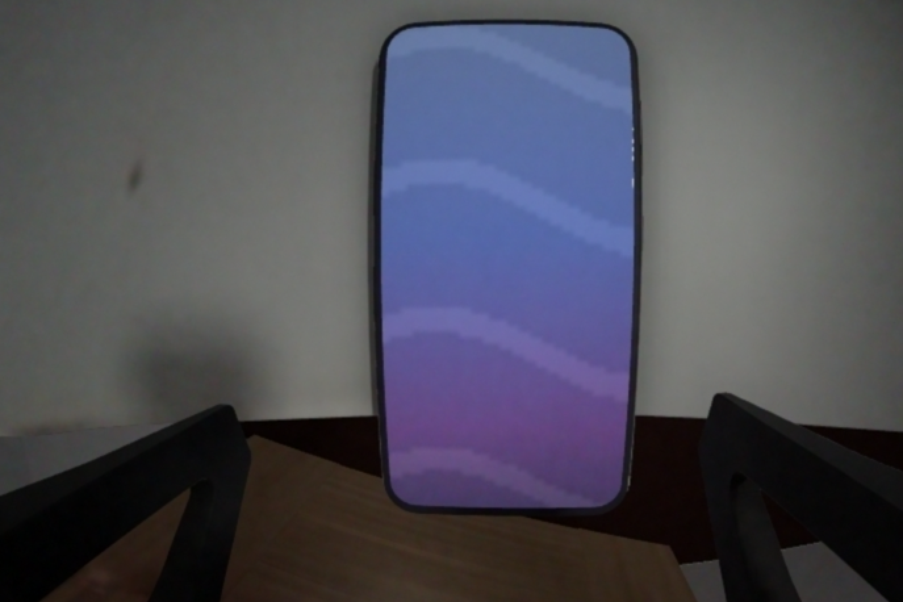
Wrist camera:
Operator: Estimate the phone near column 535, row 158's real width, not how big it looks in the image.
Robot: 7 cm.
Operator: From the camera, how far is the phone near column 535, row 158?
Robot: 12 cm.
